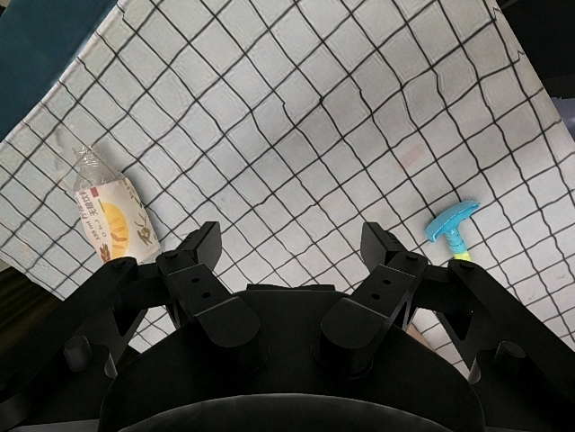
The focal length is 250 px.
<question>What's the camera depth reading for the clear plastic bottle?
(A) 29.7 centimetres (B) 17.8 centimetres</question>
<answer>A</answer>
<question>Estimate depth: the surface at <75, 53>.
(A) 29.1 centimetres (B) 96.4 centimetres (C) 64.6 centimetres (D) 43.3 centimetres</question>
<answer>A</answer>
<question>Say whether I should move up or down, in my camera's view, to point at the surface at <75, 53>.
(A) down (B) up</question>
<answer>B</answer>
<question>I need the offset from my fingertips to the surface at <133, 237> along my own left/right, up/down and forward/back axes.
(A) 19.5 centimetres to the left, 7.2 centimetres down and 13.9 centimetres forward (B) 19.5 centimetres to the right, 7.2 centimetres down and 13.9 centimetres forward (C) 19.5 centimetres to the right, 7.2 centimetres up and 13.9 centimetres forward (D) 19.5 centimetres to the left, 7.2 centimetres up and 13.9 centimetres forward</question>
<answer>A</answer>
